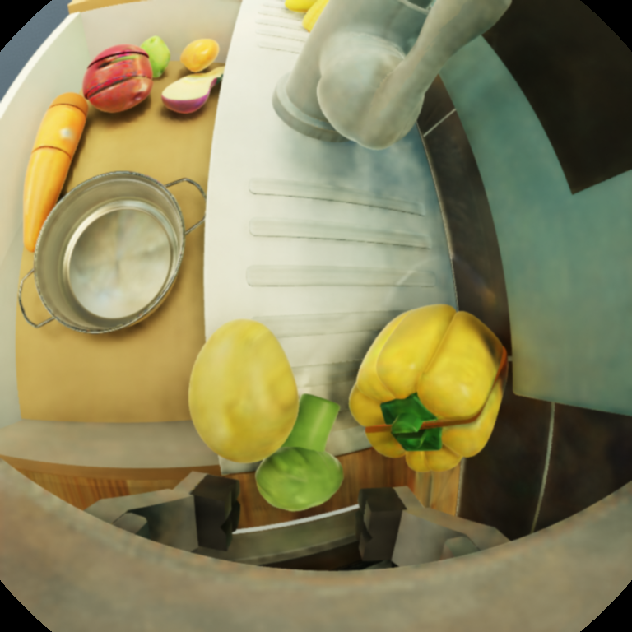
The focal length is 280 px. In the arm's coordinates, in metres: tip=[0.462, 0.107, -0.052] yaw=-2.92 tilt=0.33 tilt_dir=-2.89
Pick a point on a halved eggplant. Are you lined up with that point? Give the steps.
Halved eggplant: at (182, 99)
Where the gripper would land: (285, 482)
Gap right in the image ≈ -0.088 m
Gap up in the image ≈ 0.224 m
Image right, in the arm's axes = (cos(yaw), sin(yaw)) = (cos(-2.92), sin(-2.92)) = (-0.976, -0.220)
Image up, in the arm's axes = (-sin(yaw), cos(yaw)) = (0.220, -0.976)
Move = gap right · image right + gap up · image up = -0.088 · (-0.976, -0.220) + 0.224 · (0.220, -0.976) = (0.135, -0.199) m
Target = tip + move = (0.462, 0.107) + (0.135, -0.199) = (0.597, -0.092) m
Distance to move = √(0.135² + (-0.199)²) = 0.240 m
Lined up (within 0.02 m)? 0.240 ≥ 0.02, so no
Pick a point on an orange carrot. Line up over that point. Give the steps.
Orange carrot: at (65, 133)
Where the gripper would land: (285, 482)
Gap right in the image ≈ -0.165 m
Gap up in the image ≈ 0.176 m
Image right, in the arm's axes = (cos(yaw), sin(yaw)) = (cos(-2.92), sin(-2.92)) = (-0.976, -0.220)
Image up, in the arm's axes = (-sin(yaw), cos(yaw)) = (0.220, -0.976)
Move = gap right · image right + gap up · image up = -0.165 · (-0.976, -0.220) + 0.176 · (0.220, -0.976) = (0.200, -0.135) m
Target = tip + move = (0.462, 0.107) + (0.200, -0.135) = (0.662, -0.028) m
Distance to move = √(0.200² + (-0.135)²) = 0.241 m
Lined up already (within 0.02 m)? 0.241 ≥ 0.02, so no
